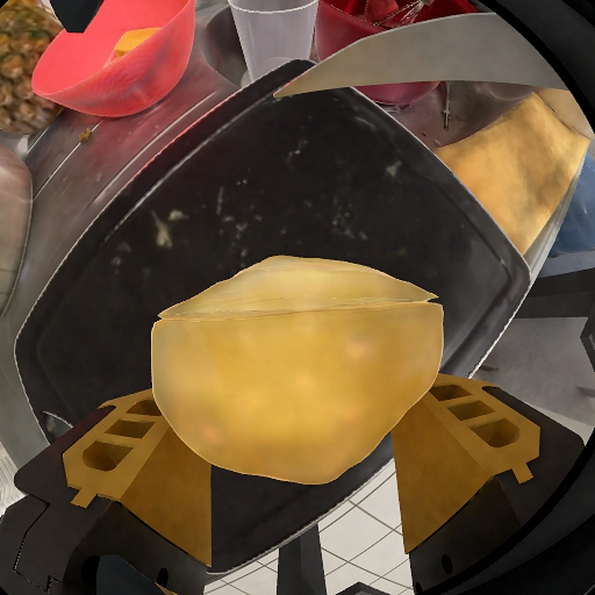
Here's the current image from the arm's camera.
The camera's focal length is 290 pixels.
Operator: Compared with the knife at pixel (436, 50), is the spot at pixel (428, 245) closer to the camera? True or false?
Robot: False
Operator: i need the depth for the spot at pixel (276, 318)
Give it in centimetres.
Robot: 5
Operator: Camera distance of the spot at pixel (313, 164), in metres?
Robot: 0.16
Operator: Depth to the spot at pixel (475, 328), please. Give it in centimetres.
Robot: 15
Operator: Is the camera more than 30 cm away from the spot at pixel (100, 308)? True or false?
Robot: False
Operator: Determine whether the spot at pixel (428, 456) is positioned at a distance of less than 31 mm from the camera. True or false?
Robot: False
